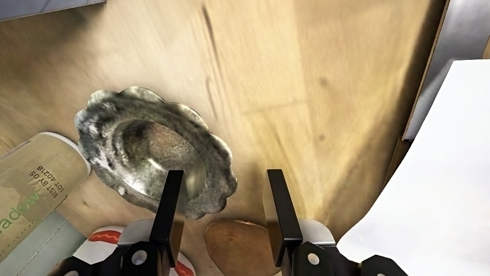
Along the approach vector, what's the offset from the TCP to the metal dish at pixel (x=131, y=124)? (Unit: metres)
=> Looks like 0.026 m.
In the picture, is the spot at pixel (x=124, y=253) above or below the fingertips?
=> The spot at pixel (x=124, y=253) appears below the fingertips in the picture.
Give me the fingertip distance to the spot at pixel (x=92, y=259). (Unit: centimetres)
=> The fingertips are 16.7 cm from the spot at pixel (x=92, y=259).
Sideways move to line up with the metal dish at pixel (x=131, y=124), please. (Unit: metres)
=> It's 0.053 m to the left.
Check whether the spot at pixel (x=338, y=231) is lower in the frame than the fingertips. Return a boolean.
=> True.
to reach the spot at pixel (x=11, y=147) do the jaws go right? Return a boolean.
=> False
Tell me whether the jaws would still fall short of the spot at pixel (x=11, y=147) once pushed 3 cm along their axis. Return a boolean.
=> True
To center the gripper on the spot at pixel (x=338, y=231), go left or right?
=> Right, no doubt.
